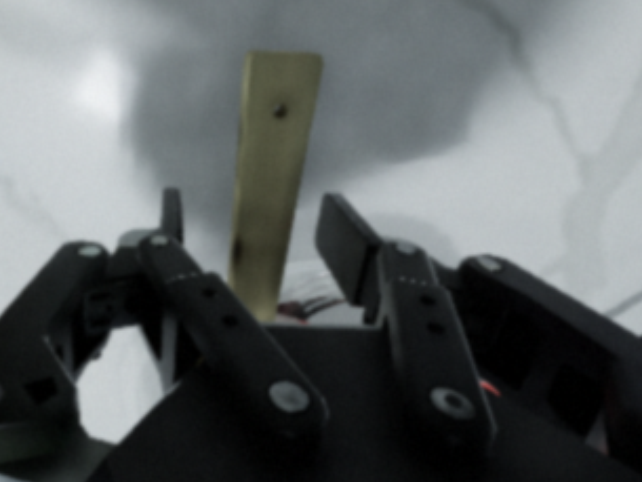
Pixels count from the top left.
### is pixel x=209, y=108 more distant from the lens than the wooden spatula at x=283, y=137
yep

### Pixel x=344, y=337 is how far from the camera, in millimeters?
107 mm

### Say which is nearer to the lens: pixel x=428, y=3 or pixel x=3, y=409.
pixel x=3, y=409

